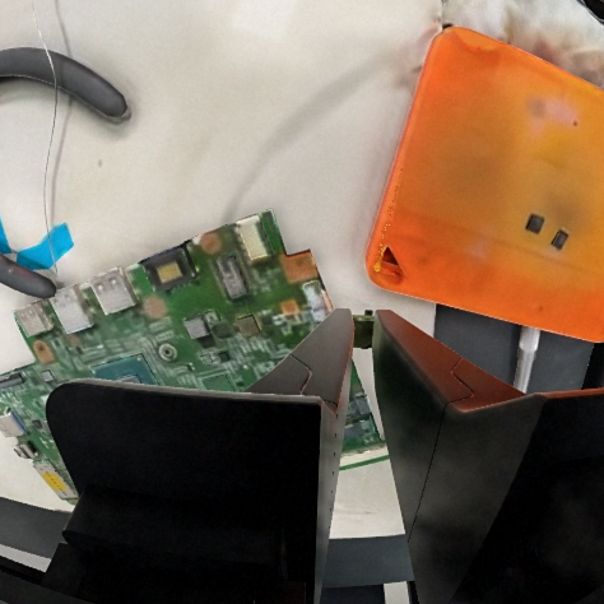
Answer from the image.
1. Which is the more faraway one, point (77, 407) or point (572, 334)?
point (572, 334)
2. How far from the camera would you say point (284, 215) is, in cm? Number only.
13.0
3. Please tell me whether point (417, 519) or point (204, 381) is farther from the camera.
point (204, 381)
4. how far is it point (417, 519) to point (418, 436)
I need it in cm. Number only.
1.6
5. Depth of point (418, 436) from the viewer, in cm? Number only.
7.0
